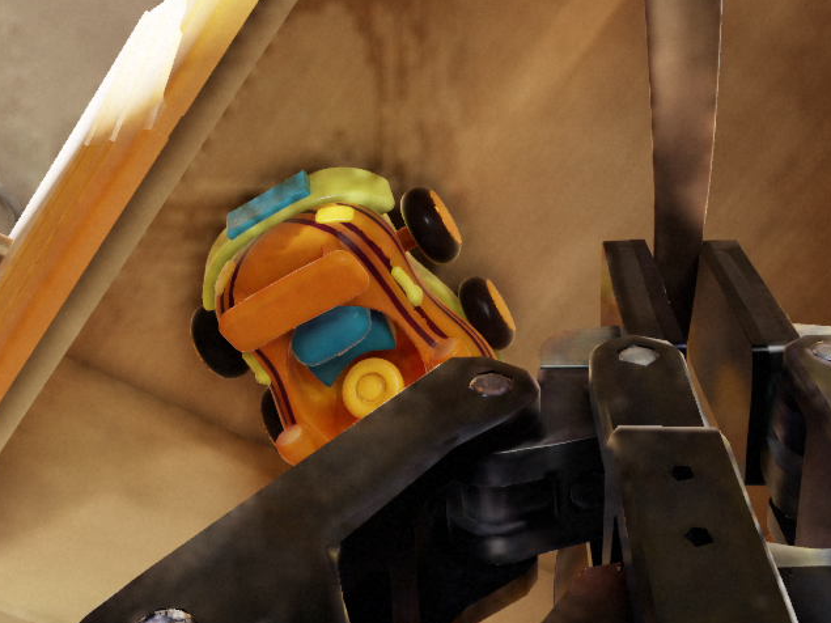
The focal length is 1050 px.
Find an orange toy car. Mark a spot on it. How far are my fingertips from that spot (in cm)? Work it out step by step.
Where the fingertips would meet: pixel (668, 297), depth: about 17.2 cm
Orange toy car: pixel (334, 296), depth: about 32.4 cm
Forward = object depth - fingertip depth = 32.4 - 17.2 = 15.2 cm
Right of the fingertips: about -7.4 cm
Down from the fingertips: about 1.8 cm
Distance = sqrt(forward^2 + right^2 + down^2) = sqrt(15.2^2 + (-7.4)^2 + 1.8^2) = 17.0 cm
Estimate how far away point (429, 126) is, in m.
0.370
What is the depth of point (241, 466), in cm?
39.8
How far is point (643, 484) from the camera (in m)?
0.096
